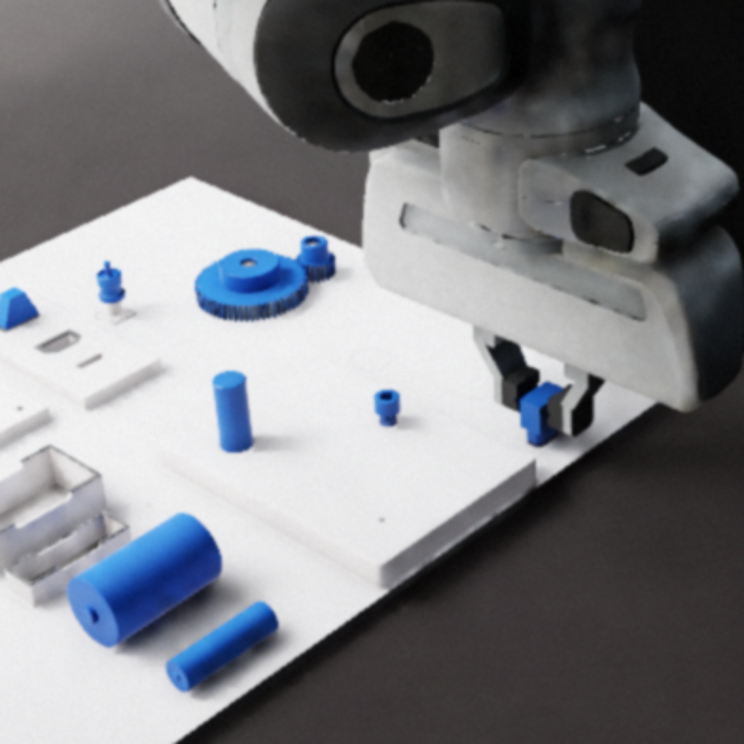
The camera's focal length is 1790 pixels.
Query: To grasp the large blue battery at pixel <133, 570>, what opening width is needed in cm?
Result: 3.2
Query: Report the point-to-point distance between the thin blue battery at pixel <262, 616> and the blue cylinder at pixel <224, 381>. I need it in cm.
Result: 13.3
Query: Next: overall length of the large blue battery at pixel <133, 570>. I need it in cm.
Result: 6.6
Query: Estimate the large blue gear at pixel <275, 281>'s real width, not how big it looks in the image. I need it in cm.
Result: 6.3
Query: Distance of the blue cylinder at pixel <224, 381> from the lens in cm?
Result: 83.1
